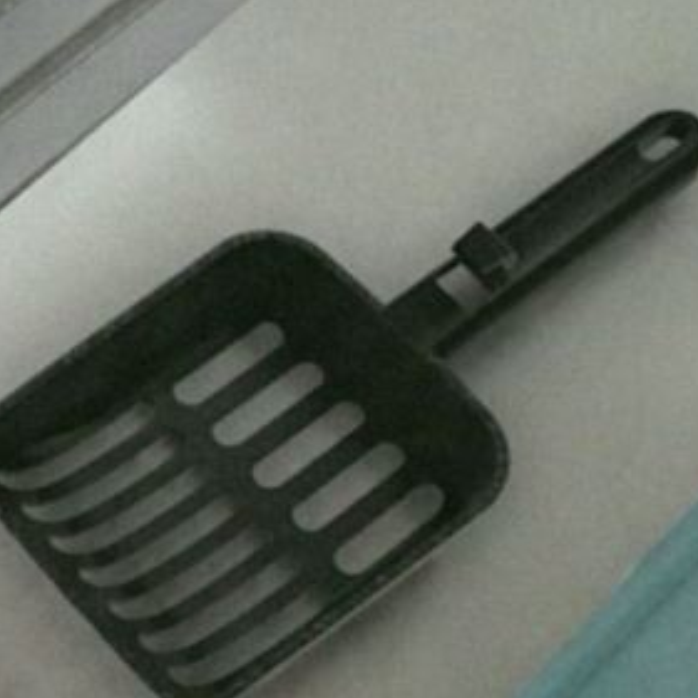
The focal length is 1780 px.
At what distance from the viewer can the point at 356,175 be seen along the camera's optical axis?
518 millimetres

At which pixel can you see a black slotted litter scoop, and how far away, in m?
(187, 314), 0.473 m

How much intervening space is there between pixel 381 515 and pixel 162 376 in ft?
0.23

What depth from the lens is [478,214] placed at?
1.689ft

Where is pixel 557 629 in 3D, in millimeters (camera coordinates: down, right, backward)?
(71, 53, -454)

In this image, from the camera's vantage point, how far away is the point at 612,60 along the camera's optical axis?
0.55 metres

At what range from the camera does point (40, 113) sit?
0.54m

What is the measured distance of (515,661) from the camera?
0.45 m

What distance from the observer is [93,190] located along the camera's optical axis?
1.671 ft

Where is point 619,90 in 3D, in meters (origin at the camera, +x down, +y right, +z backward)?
(-0.075, 0.079, -0.540)

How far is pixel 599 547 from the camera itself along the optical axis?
1.530 ft

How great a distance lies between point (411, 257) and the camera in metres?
0.51

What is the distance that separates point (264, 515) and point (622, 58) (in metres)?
0.19
